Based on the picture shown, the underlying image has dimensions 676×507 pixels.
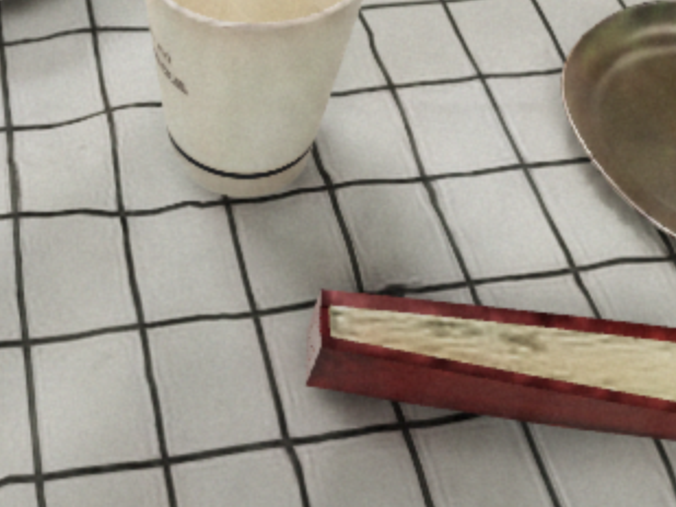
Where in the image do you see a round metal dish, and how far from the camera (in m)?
(642, 97), 0.355 m

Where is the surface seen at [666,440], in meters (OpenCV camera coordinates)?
(0.100, 0.060, 0.262)

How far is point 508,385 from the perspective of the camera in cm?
23.8

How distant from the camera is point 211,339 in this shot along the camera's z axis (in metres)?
0.253

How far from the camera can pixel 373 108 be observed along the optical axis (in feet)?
1.076

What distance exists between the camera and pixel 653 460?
25.8cm

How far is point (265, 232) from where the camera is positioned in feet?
0.928

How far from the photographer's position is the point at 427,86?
1.116 ft

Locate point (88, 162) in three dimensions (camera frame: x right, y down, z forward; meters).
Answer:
(-0.091, -0.033, 0.281)

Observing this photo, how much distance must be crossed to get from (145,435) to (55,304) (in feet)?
0.183

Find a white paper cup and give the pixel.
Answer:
(230, 66)

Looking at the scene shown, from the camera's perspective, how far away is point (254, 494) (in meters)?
0.224

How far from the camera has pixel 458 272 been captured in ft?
0.943
